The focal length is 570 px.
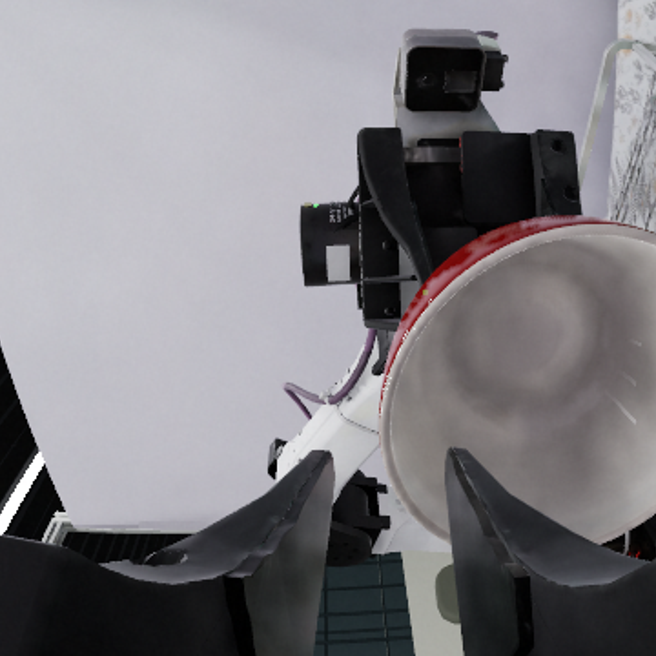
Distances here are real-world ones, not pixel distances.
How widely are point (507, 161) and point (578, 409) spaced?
14.0 cm

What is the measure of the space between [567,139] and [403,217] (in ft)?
0.340

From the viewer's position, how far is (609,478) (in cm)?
18.9

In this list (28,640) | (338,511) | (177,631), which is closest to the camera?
(28,640)

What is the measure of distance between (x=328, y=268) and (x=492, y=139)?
0.136 m

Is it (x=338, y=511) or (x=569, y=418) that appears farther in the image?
(x=338, y=511)

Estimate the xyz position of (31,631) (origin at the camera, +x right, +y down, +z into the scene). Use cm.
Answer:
(-1.9, 1.9, 2.9)

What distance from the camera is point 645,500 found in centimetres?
17.3

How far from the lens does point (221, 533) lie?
0.087 meters

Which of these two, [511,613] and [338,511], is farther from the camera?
[338,511]

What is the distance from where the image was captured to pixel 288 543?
0.090m

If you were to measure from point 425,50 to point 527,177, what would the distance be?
8.5cm

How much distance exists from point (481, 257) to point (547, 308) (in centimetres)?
7.9

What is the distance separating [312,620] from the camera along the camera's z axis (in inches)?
4.51

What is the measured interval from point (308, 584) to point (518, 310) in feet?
0.430

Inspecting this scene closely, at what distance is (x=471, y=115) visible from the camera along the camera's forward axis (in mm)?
299

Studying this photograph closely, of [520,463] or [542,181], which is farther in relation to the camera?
[542,181]

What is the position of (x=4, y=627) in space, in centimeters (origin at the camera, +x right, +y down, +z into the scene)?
(-2.1, 1.9, 2.9)

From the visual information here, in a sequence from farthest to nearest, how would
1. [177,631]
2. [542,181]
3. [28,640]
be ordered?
[542,181]
[177,631]
[28,640]

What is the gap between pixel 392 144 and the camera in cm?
26.9

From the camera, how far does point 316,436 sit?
482 mm

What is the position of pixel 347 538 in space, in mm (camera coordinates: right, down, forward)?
(16, 201, 523)

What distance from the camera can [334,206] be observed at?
1.218 feet
